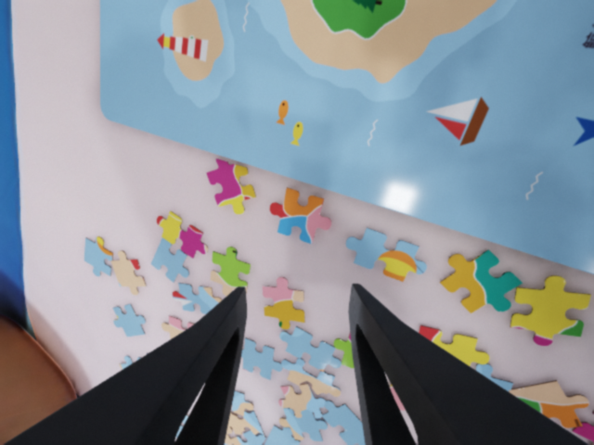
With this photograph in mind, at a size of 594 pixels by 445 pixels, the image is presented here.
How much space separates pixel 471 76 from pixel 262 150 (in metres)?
0.099

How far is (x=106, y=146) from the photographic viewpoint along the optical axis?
0.198 meters

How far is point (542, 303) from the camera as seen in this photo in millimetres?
136

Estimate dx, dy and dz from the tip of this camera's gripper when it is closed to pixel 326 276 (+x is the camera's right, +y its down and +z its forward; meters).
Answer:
(0.017, 0.002, 0.056)

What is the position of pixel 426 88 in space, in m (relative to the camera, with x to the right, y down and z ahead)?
(0.055, -0.057, 0.126)

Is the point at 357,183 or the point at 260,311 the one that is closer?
the point at 357,183

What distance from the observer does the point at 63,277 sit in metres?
0.255

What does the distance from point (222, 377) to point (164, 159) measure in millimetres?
140

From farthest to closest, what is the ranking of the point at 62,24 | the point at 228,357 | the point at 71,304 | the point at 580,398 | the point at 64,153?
the point at 71,304 > the point at 64,153 > the point at 62,24 > the point at 580,398 > the point at 228,357

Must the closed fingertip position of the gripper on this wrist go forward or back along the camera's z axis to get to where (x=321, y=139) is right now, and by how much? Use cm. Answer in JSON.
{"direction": "forward", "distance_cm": 3.1}

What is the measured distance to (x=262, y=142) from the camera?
0.157 m

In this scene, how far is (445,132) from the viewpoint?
12.8cm

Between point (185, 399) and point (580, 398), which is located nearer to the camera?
point (185, 399)

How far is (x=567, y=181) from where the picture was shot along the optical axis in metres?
0.119

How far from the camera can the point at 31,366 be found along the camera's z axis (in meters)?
0.277

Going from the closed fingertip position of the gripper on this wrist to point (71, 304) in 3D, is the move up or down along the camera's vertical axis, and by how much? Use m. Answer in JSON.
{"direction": "down", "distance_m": 0.044}

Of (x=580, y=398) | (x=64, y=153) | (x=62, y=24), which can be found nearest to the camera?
(x=580, y=398)

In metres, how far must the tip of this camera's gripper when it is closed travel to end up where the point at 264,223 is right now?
0.069

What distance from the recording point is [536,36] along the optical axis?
4.32 inches

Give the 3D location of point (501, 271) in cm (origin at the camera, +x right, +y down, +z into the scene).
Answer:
(9.7, 2.3, 14.0)

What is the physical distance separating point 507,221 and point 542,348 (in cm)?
6.8

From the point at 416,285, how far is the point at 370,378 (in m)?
0.076

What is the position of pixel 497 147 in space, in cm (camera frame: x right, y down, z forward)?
(8.3, -3.1, 12.3)

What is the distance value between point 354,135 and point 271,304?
11.4 centimetres

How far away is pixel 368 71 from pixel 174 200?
0.452 ft

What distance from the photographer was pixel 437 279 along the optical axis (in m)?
0.151

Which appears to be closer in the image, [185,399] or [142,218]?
[185,399]
